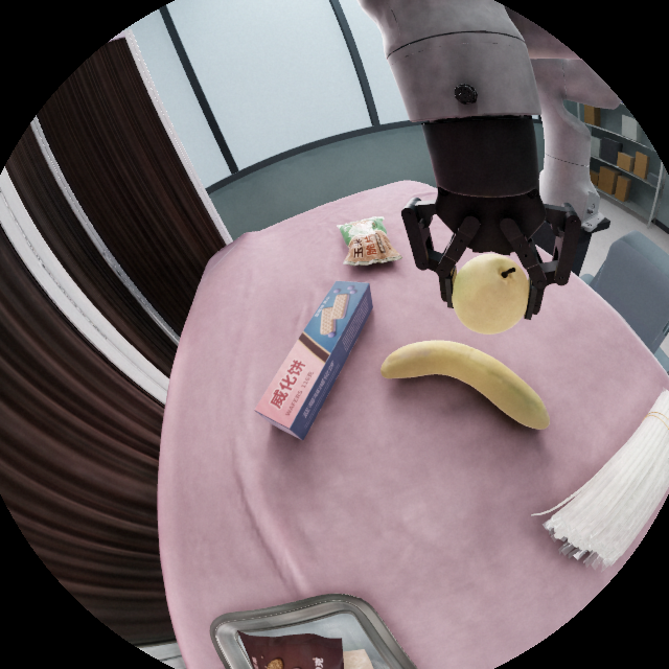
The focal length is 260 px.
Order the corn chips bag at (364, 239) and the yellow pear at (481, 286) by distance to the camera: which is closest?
yellow pear
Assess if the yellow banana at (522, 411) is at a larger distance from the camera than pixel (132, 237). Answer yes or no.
No.
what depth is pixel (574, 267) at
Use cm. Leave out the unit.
42.6
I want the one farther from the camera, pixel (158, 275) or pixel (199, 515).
pixel (158, 275)
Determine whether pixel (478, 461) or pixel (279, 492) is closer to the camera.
pixel (478, 461)
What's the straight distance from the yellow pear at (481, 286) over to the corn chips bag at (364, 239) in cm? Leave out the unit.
30.1
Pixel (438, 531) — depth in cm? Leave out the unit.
16.5
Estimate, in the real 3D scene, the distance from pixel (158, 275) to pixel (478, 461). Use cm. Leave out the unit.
87.7
